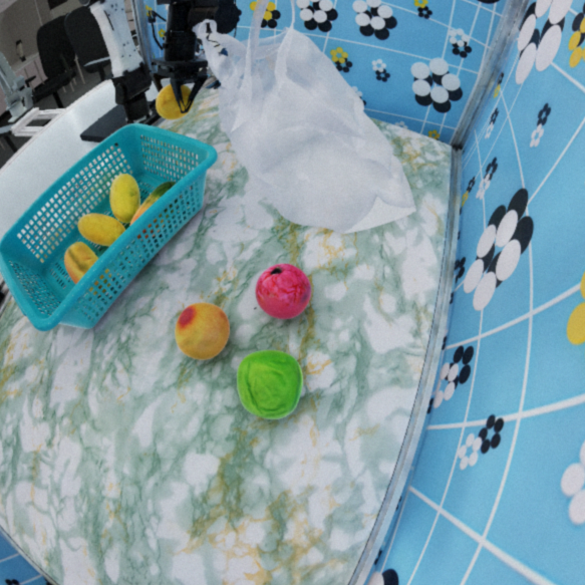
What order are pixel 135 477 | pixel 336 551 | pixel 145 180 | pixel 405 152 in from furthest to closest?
pixel 405 152
pixel 145 180
pixel 135 477
pixel 336 551

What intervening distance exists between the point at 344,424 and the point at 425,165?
54.1 cm

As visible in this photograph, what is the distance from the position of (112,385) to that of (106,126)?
0.67 metres

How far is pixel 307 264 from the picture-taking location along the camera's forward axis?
17.25 inches

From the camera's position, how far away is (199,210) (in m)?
0.48

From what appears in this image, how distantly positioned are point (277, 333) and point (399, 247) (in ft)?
0.78

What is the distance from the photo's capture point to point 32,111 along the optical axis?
0.77 metres

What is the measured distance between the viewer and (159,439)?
1.047 feet

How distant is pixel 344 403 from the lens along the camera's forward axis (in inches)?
13.58

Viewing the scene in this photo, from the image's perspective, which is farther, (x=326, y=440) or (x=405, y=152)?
(x=405, y=152)

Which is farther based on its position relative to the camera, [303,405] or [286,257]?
[286,257]

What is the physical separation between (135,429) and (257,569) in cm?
22.6

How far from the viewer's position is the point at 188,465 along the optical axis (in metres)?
0.31

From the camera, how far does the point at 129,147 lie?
1.594 ft

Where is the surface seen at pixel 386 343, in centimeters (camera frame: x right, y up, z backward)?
(12.4, -6.7, -38.2)

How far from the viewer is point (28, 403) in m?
0.32

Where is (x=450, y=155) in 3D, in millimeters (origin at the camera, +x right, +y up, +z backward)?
(365, 328, -596)
